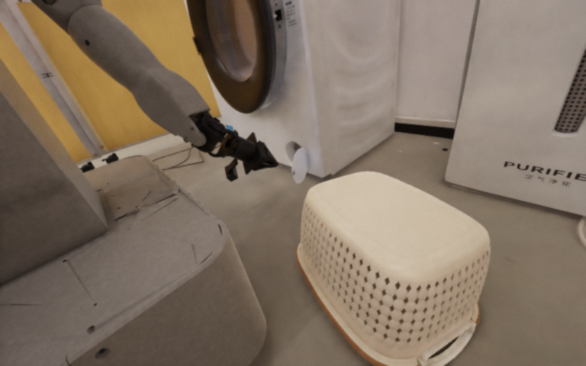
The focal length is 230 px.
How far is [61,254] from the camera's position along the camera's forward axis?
0.278m

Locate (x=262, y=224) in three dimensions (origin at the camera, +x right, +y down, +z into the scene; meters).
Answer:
(-0.082, 0.114, 0.637)

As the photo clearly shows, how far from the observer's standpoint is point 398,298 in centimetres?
25.8

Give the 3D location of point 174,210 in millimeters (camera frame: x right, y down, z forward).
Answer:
(-163, 37, 320)

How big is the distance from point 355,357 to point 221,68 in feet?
2.990

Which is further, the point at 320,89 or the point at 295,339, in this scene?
the point at 320,89

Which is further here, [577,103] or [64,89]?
[64,89]

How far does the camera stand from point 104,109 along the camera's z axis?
1.205 meters

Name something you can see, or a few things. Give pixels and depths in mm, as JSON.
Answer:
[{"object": "cream laundry basket", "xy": [412, 245], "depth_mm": 282}]

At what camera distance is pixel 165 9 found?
47.89 inches

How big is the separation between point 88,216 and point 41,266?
6.9cm

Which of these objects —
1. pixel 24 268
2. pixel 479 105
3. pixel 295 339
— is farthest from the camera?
pixel 479 105

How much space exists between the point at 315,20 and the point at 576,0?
1.428 ft

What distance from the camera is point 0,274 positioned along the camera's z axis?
0.249 m

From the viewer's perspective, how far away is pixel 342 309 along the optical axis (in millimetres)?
338

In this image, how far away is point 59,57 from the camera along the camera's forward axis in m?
1.049

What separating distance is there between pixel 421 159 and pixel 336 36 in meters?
0.472

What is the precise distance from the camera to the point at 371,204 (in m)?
0.366
